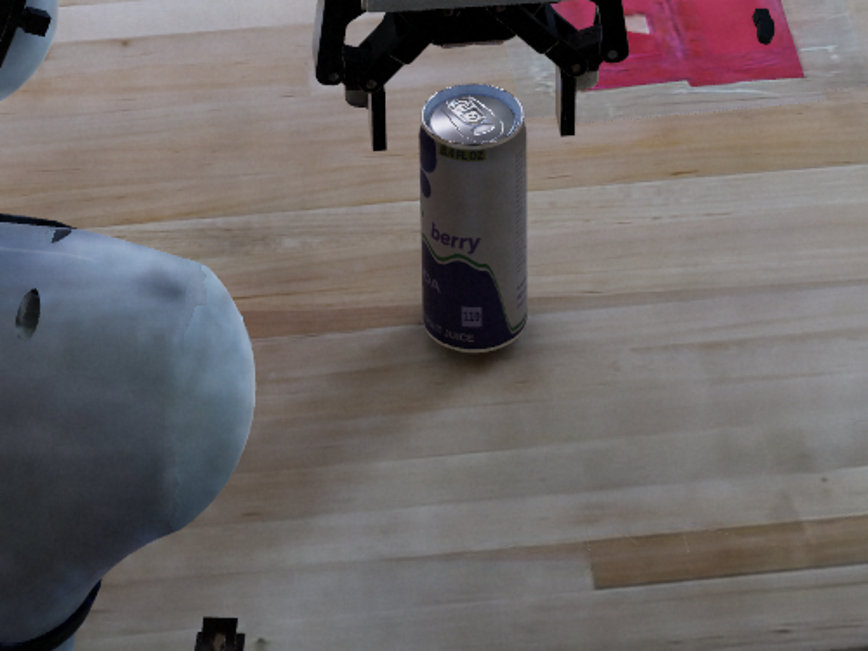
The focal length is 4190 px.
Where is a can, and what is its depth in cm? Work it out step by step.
Pixel: (492, 170)
Edge pixels: (471, 83), (477, 352)
Size in the image = √((477 - 471)² + (352 - 83)²) = 269 px
Real size ≈ 13.9 cm
Distance from the camera = focal length × real size / size in the image = 4190 × 13.9 / 269 = 216.5 cm
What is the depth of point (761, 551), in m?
2.002
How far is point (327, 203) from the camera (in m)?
2.213
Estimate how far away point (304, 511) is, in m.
2.019
